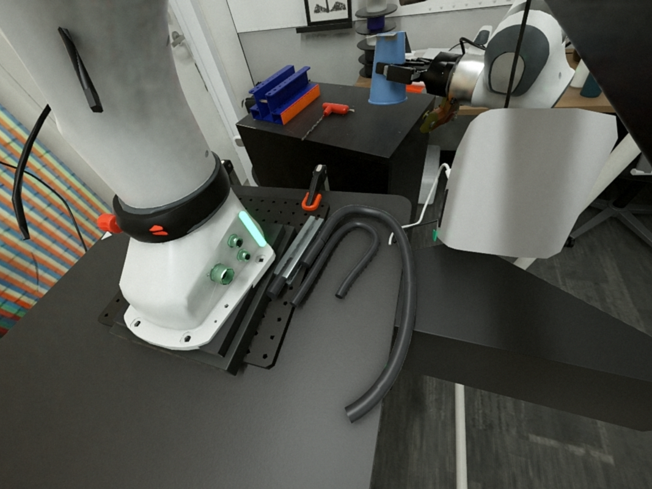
Going straight from the black cable @ 404,328 to the filament spool @ 369,11 covers 60.8 inches.
Behind the black cable @ 404,328, at a greater camera distance, sits the filament spool @ 369,11, by 37.4 inches.
When the blue wrench holder @ 280,90 and the large blue cup @ 393,92 are compared by camera distance, the farther is the blue wrench holder.
Measured from the camera, the spot at 340,37 is 62.9 inches away.
Of the two, the spot at 93,161 and the spot at 548,24, the farther is the spot at 548,24.
The spot at 568,178 has a depth from the camera of 10.0 inches.
From where the picture was taken, the spot at 146,426 is about 13.0 inches away.
